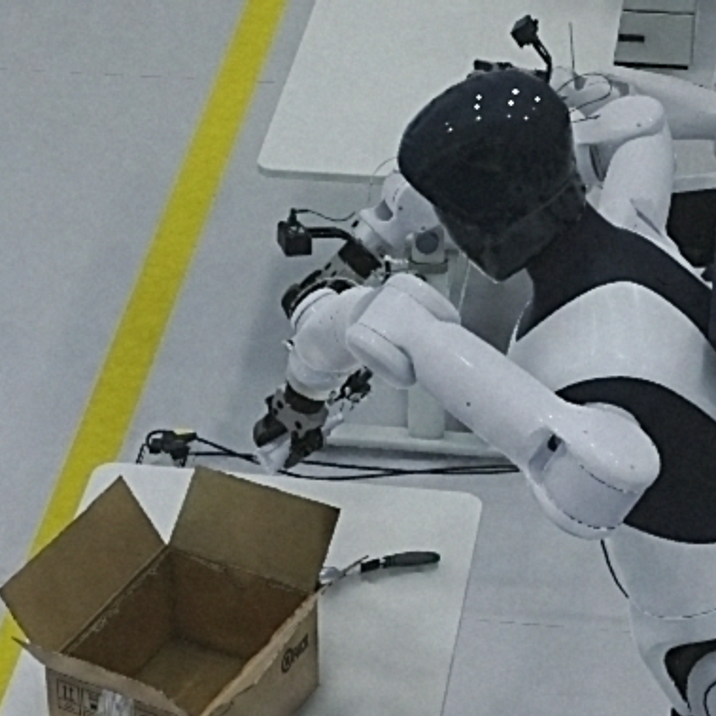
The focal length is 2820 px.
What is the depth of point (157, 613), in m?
3.876
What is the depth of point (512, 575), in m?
5.086
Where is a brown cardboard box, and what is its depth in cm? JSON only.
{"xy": [252, 630], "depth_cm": 385.2}
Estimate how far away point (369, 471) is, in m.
5.365
